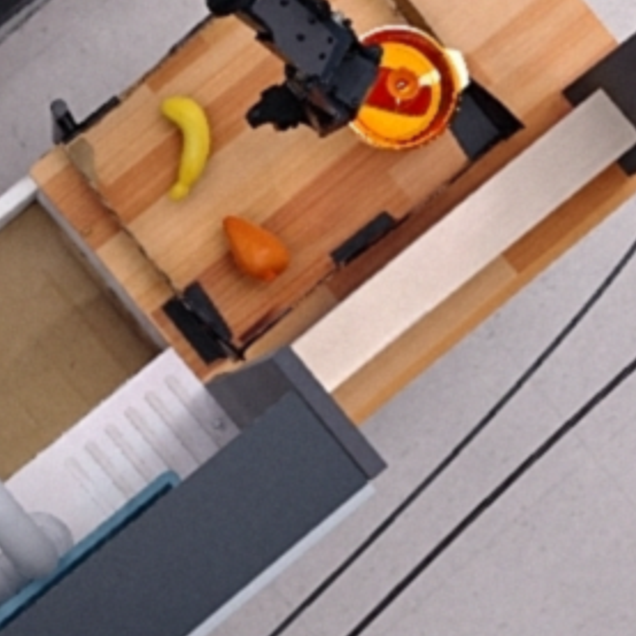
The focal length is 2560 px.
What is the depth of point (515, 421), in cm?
237.1
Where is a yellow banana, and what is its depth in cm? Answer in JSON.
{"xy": [191, 157], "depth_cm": 180.6}
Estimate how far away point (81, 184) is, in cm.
181.1
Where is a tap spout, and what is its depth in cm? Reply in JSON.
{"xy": [35, 552], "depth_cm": 157.7}
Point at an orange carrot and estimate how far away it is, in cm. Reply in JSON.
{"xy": [246, 249], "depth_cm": 179.0}
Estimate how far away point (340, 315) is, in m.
1.695
